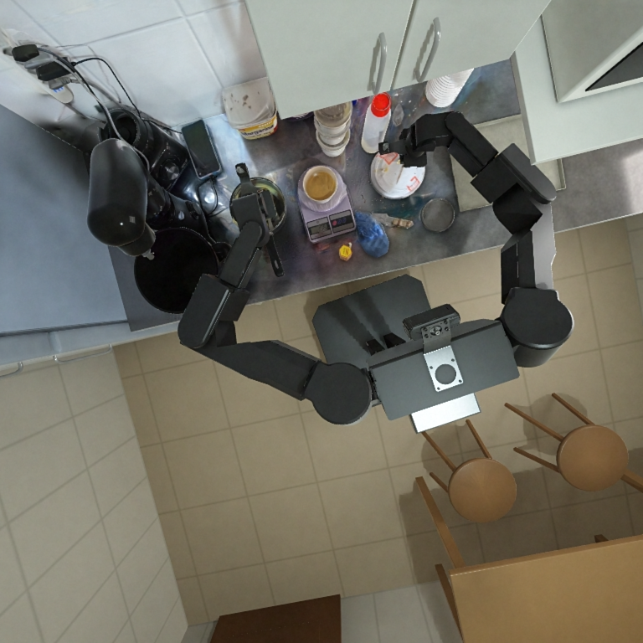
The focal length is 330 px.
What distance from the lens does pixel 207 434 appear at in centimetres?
207.2

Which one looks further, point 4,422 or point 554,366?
point 554,366

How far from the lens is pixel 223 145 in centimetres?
108.3

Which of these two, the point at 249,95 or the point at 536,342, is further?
the point at 249,95

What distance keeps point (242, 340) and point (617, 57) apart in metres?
1.855

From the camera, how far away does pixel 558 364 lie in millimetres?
1954

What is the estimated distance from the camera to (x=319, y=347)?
2005 mm

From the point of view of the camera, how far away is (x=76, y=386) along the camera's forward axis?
1725mm

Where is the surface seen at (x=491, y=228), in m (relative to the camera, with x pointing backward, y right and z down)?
(-1.068, 0.545, -0.297)

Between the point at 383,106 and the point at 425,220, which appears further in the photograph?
the point at 425,220

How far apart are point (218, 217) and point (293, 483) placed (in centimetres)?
167.5

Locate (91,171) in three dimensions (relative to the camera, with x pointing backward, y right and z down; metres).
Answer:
(-0.737, -0.510, -0.333)

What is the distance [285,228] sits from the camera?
1094 millimetres

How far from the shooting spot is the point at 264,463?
81.48 inches

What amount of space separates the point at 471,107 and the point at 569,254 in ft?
4.322

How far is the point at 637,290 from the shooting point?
1.899m

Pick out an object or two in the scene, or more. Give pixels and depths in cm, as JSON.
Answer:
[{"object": "margarine tub lid", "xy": [240, 100], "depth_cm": 96.2}, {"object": "white cup", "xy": [316, 186], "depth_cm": 101.2}, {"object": "phone", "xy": [202, 164], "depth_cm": 107.3}, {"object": "black stand mixer", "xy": [140, 208], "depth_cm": 70.1}]

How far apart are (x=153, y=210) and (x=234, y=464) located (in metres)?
1.709
